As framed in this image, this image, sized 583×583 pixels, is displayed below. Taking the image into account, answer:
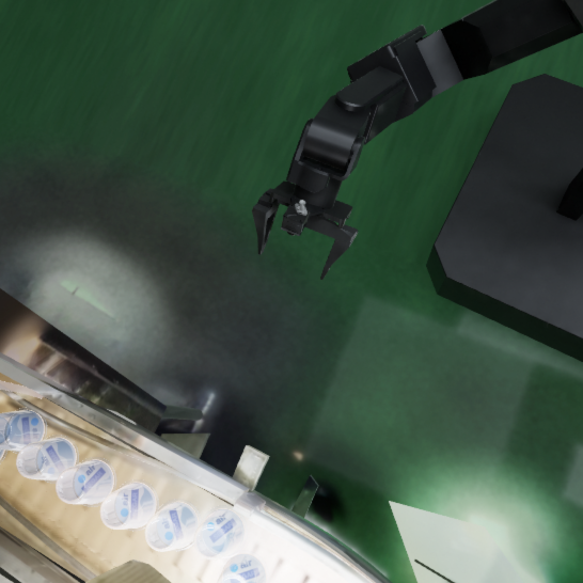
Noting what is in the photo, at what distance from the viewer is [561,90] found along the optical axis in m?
1.654

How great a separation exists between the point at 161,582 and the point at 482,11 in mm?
857

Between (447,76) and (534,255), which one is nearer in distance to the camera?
(447,76)

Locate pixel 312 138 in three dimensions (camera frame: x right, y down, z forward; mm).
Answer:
(26, -189, 787)

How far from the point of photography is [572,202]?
149.9cm

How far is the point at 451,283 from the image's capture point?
5.313 feet

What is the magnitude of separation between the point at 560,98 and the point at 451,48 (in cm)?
81.3

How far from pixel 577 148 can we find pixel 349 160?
105.6 cm

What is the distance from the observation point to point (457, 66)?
3.258 feet

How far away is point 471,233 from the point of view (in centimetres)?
160.1

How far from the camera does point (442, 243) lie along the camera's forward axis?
5.259 feet

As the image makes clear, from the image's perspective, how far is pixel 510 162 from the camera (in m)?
1.628

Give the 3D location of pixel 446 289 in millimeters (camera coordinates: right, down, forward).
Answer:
(407, -5, 1695)

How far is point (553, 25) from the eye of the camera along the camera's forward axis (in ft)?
2.615

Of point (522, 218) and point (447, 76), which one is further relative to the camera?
point (522, 218)

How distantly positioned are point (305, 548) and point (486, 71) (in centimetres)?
71.8

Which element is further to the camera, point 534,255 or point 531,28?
point 534,255
